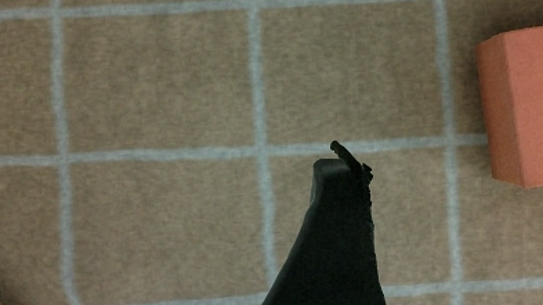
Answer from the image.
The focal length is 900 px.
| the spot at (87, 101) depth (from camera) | 23.9 cm |
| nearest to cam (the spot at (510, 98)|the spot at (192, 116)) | the spot at (510, 98) |
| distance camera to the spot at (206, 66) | 23.6 cm |
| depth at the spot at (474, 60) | 23.2 cm |
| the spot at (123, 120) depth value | 23.9 cm |
